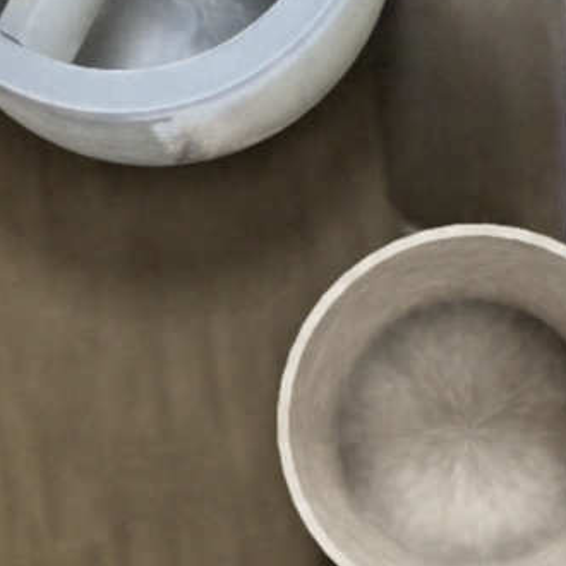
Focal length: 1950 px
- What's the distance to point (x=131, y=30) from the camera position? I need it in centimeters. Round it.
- About 33 cm
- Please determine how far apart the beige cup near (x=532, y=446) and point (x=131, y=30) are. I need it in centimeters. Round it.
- About 10 cm
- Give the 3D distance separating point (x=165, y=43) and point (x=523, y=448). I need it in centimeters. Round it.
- About 9 cm
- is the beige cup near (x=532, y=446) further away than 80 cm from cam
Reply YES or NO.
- NO
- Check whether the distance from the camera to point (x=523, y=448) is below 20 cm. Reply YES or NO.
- NO
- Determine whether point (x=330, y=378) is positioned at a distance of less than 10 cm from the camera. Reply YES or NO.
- NO
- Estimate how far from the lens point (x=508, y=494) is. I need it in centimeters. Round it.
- About 32 cm
